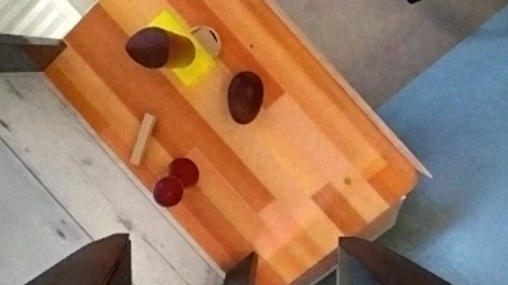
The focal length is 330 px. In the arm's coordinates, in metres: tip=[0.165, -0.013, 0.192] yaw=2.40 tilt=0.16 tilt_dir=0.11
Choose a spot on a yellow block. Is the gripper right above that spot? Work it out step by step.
Yellow block: at (207, 63)
Spot straight below the gripper: (260, 119)
Offset right in the picture ≈ -0.042 m
Offset up in the picture ≈ 0.062 m
Picture right, in the arm's axes = (cos(yaw), sin(yaw)) = (cos(2.40), sin(2.40)) = (-0.737, 0.675)
Picture up, in the arm's axes = (-sin(yaw), cos(yaw)) = (-0.675, -0.737)
Move = offset right × picture right + offset up × picture up = -0.042 × (-0.737, 0.675) + 0.062 × (-0.675, -0.737) = (-0.011, -0.074) m
Goal = tip + move = (0.165, -0.013) + (-0.011, -0.074) = (0.154, -0.087) m
Length of the move = √((-0.011)² + (-0.074)²) = 0.075 m
Lined up (within 0.02 m)? 0.075 ≥ 0.02, so no
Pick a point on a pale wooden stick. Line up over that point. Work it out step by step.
Pale wooden stick: at (135, 156)
Spot straight below the gripper: (260, 119)
Offset right in the picture ≈ -0.144 m
Offset up in the picture ≈ -0.044 m
Picture right, in the arm's axes = (cos(yaw), sin(yaw)) = (cos(2.40), sin(2.40)) = (-0.737, 0.675)
Picture up, in the arm's axes = (-sin(yaw), cos(yaw)) = (-0.675, -0.737)
Move = offset right × picture right + offset up × picture up = -0.144 × (-0.737, 0.675) + (-0.044) × (-0.675, -0.737) = (0.136, -0.065) m
Goal = tip + move = (0.165, -0.013) + (0.136, -0.065) = (0.301, -0.078) m
Length of the move = √(0.136² + (-0.065)²) = 0.151 m
Lined up before moving (within 0.02 m)? 0.151 ≥ 0.02, so no
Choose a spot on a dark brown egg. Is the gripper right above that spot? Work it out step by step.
Dark brown egg: at (248, 89)
Spot straight below the gripper: (260, 119)
Offset right in the picture ≈ -0.013 m
Offset up in the picture ≈ 0.037 m
Picture right, in the arm's axes = (cos(yaw), sin(yaw)) = (cos(2.40), sin(2.40)) = (-0.737, 0.675)
Picture up, in the arm's axes = (-sin(yaw), cos(yaw)) = (-0.675, -0.737)
Move = offset right × picture right + offset up × picture up = -0.013 × (-0.737, 0.675) + 0.037 × (-0.675, -0.737) = (-0.015, -0.036) m
Goal = tip + move = (0.165, -0.013) + (-0.015, -0.036) = (0.150, -0.049) m
Length of the move = √((-0.015)² + (-0.036)²) = 0.039 m
Lined up (within 0.02 m)? 0.039 ≥ 0.02, so no
